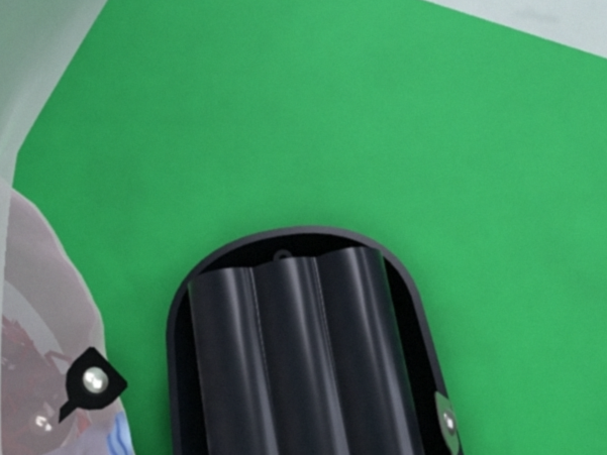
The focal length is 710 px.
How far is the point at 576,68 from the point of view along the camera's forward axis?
196 mm

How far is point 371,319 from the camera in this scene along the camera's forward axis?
14.2 centimetres

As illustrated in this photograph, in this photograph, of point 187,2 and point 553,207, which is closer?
point 553,207

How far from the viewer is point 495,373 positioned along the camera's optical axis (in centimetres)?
16.5

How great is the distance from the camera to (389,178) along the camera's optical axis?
7.26 inches

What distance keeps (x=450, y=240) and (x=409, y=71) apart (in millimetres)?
50

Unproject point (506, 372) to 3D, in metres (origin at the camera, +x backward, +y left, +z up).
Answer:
(-0.165, -0.048, -0.034)

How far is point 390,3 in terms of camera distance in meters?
0.204

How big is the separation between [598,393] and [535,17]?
0.105 meters

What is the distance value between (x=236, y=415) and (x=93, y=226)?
71 millimetres

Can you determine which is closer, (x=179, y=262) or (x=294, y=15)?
(x=179, y=262)

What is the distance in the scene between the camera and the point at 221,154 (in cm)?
18.7

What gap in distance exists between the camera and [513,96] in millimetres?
193

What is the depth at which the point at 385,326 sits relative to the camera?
143mm

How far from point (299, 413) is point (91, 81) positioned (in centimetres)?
11.3

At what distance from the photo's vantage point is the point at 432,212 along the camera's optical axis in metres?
0.181

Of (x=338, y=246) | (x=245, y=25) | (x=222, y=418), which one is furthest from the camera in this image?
(x=245, y=25)

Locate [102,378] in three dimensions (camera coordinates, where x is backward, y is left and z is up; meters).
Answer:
(-0.133, 0.039, -0.029)

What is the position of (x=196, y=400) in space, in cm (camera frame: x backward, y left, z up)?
(-15.2, 2.4, -3.8)

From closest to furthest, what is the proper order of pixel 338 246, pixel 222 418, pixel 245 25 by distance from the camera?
pixel 222 418
pixel 338 246
pixel 245 25

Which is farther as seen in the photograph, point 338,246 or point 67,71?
point 67,71
